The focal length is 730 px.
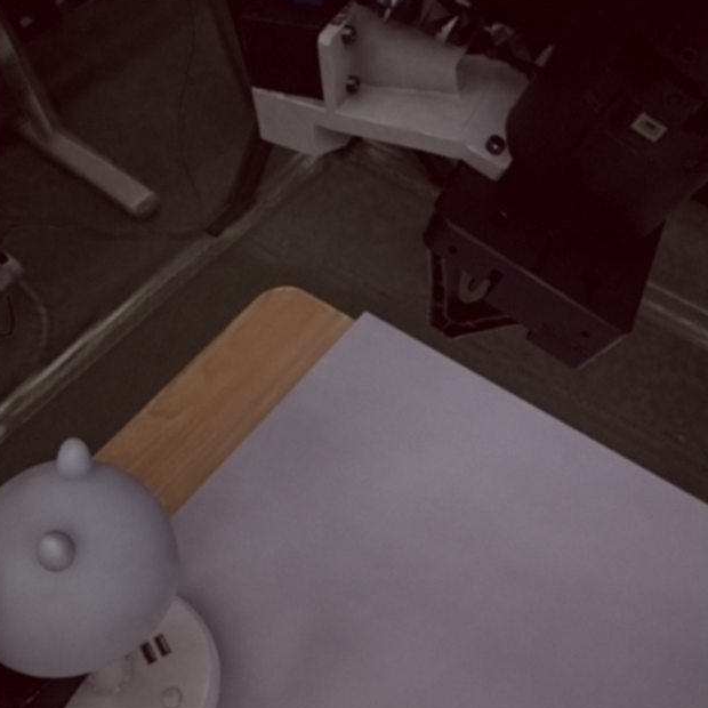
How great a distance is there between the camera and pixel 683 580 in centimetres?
46.2

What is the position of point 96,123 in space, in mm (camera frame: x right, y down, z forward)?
(-614, -549, 1742)

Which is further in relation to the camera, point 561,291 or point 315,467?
point 315,467

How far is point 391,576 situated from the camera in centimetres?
48.3

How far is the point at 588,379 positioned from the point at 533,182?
1059mm

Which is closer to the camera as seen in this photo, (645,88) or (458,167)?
(645,88)

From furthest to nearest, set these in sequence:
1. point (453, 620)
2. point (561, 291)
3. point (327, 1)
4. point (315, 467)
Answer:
point (315, 467), point (453, 620), point (327, 1), point (561, 291)

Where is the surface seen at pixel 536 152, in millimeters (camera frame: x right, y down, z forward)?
(51, -56, 203)

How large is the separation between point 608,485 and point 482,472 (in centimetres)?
8.5

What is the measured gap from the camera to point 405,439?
0.54 m

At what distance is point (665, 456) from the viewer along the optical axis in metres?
1.12

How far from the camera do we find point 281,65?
0.23 meters

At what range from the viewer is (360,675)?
450 mm

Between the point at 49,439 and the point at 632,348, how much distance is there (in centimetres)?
100.3

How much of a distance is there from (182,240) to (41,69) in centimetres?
79.9

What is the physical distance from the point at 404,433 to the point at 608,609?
0.588 feet

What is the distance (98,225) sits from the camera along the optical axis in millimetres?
1541

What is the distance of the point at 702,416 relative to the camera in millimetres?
1150

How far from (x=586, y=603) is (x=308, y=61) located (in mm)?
378

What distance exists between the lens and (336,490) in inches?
20.55

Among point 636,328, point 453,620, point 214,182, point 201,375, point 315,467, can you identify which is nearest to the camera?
point 453,620

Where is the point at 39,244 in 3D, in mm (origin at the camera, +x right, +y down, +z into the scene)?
(-658, -228, 1527)

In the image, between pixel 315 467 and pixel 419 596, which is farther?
pixel 315 467
